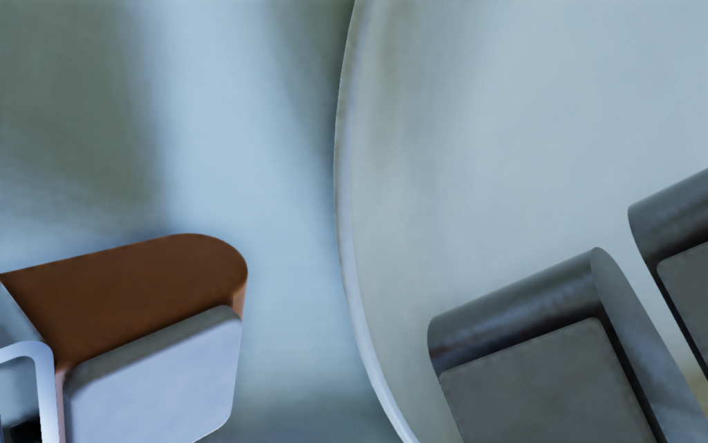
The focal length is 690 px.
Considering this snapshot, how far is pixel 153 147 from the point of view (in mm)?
114

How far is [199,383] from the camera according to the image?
93mm

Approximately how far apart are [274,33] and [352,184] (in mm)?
33

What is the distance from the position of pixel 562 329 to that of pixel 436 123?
0.161 ft

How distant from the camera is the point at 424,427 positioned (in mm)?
125

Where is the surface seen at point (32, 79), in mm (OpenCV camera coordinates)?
(-48, -21, 104)

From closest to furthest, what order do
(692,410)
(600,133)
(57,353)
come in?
(57,353), (692,410), (600,133)

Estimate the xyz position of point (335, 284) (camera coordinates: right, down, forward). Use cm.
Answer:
(-0.4, 1.3, 13.7)

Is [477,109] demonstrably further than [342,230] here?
Yes

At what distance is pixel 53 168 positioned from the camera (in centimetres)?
10.9

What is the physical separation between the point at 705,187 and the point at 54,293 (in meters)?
0.083

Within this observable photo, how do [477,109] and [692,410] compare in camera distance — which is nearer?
[692,410]

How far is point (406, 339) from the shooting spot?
0.126 metres

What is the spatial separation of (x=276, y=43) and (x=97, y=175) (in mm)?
37

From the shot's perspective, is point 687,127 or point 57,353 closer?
point 57,353

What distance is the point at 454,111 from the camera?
0.424 feet

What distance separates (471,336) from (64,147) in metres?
0.070

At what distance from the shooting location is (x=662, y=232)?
0.090 m

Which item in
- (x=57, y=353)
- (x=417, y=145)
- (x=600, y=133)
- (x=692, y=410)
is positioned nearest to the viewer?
(x=57, y=353)

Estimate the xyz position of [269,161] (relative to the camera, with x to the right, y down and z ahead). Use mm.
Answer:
(-15, -11, 123)

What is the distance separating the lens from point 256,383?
0.136m

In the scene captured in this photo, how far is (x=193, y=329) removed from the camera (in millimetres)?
88

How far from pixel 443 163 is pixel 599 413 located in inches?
2.22
